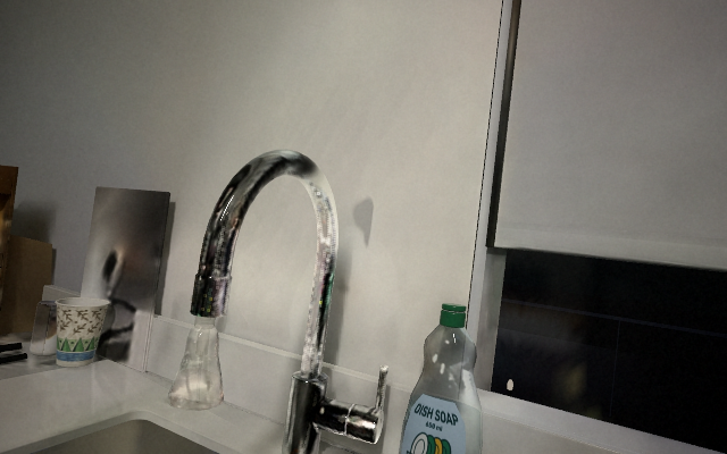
Looking through the camera, the spot at pixel 370,187 is about 25.1 inches away.
The distance between the lens and the tap lever seen at 366,422 is 20.5 inches.
Between the tap spout seen at 262,166 and the paper cup seen at 83,339, the lens is nearest to the tap spout.
The distance from the camera to the dish soap bottle seen at 450,380 is 19.1 inches.
In this image, the depth of the spot at pixel 584,51 is roughly 22.6 inches.
In camera coordinates, the spot at pixel 360,422 has a depth of 20.6 inches.
